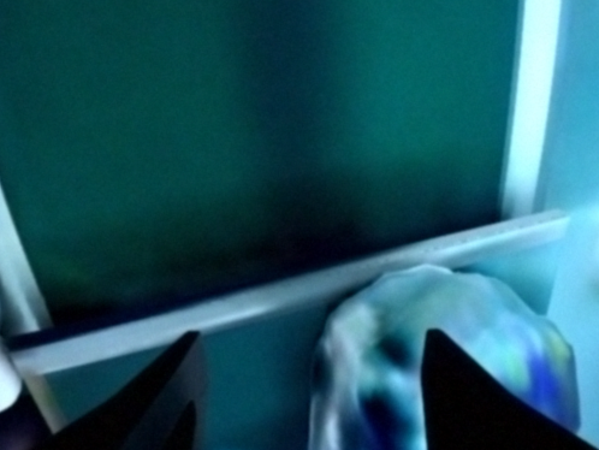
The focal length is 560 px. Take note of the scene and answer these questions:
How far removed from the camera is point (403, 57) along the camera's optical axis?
367 mm

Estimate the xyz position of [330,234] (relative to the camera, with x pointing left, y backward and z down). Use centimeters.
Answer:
(-2.3, -41.7, 0.7)

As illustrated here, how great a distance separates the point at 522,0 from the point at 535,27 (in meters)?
0.026

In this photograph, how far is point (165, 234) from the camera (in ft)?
1.182

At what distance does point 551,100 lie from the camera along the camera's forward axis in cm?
43.6

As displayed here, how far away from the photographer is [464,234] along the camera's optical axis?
1.290 feet

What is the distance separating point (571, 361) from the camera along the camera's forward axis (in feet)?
1.136

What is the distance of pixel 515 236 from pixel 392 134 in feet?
0.400

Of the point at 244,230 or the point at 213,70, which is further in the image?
the point at 244,230

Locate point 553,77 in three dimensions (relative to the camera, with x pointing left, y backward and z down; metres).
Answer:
(-0.211, -0.424, -0.126)

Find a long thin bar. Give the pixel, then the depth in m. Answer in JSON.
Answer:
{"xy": [143, 336], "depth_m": 0.310}

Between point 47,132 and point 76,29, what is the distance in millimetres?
61

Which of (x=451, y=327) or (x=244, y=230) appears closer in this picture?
(x=451, y=327)

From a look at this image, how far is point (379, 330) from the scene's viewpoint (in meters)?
0.324

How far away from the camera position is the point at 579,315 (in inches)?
25.26

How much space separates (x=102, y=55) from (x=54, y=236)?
0.381 ft

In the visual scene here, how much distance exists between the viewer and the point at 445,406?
0.094m
